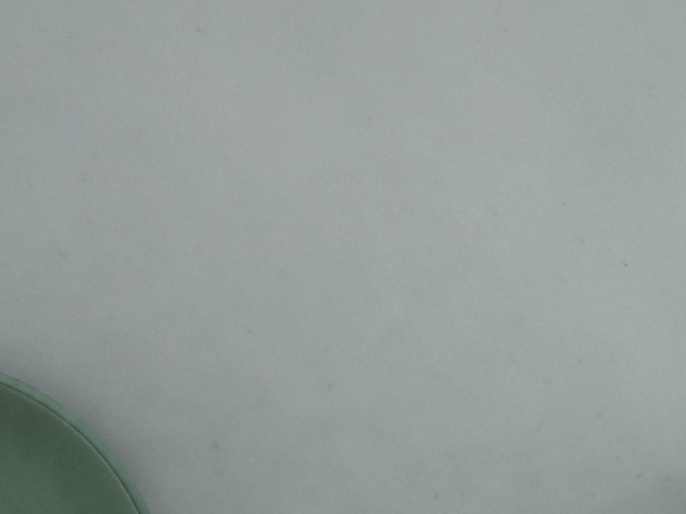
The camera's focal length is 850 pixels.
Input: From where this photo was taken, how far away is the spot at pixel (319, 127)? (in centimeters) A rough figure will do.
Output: About 33 cm.
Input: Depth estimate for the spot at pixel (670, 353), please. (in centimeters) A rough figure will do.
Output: About 33 cm.
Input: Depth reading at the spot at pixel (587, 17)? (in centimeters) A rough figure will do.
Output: About 36 cm.
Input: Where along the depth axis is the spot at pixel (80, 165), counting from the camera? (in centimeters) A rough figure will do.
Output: About 31 cm.
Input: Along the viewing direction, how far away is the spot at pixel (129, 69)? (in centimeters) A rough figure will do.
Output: About 32 cm.
